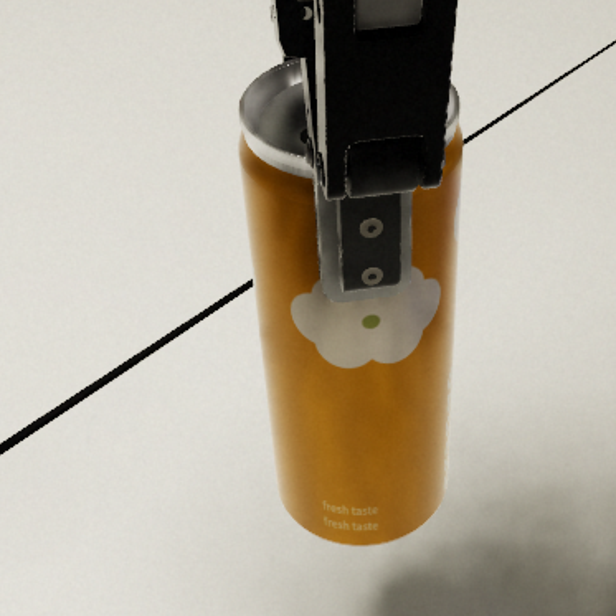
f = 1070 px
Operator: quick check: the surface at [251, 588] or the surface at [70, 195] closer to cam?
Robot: The surface at [251, 588]
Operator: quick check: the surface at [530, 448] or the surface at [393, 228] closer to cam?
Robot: The surface at [393, 228]
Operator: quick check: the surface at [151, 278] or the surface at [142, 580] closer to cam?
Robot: The surface at [142, 580]
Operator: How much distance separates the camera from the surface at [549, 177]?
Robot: ~61.8 cm
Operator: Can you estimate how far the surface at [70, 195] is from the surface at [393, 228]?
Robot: ~42.0 cm
